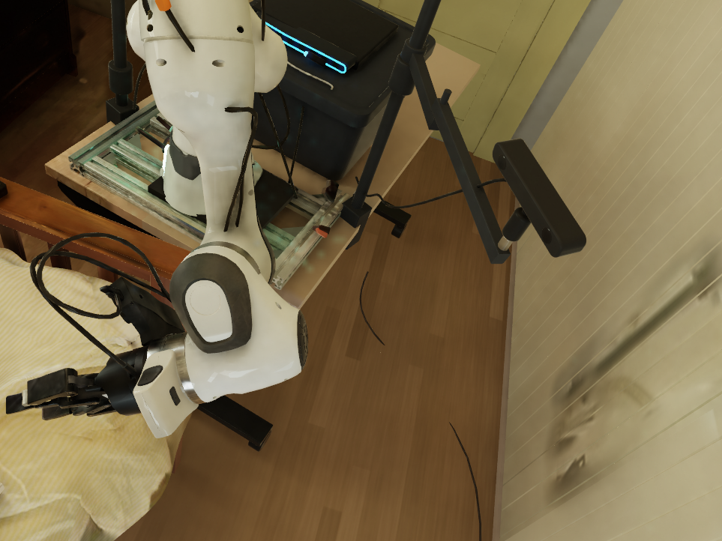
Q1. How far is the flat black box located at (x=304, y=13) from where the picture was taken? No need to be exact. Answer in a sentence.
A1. It's roughly 1.3 m from the lens.

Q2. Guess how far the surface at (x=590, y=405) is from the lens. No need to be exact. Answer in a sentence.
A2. I'd estimate 1.5 m.

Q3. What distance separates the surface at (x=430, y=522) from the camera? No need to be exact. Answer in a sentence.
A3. The depth is 1.8 m.

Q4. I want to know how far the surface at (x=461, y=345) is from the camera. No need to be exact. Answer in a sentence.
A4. The surface at (x=461, y=345) sits about 2.2 m away.

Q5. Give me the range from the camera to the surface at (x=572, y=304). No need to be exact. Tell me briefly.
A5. Close to 1.8 m.

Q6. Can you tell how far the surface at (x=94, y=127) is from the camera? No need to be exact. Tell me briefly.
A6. Approximately 2.4 m.

